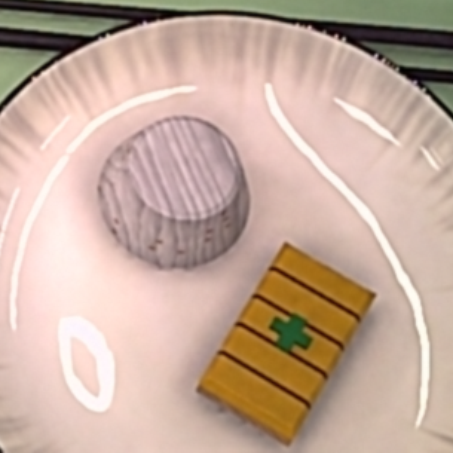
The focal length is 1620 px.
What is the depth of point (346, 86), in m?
0.530
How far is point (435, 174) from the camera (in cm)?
51.9
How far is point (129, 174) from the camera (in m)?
0.497
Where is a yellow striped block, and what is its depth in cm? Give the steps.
Pixel: (297, 355)
Edges: (241, 418), (329, 266)
Span in the image = sqrt((329 - 241)^2 + (418 - 266)^2) = 176 px
Actual span ≈ 5.4 cm
Distance from the camera = focal length * actual span / span in the image = 1620 * 5.4 / 176 = 49.7 cm
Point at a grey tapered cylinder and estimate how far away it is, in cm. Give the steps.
Pixel: (165, 214)
Edges: (141, 129), (208, 262)
Span in the image = sqrt((208 - 141)^2 + (262 - 129)^2) = 149 px
Actual span ≈ 4.8 cm
Distance from the camera = focal length * actual span / span in the image = 1620 * 4.8 / 149 = 52.2 cm
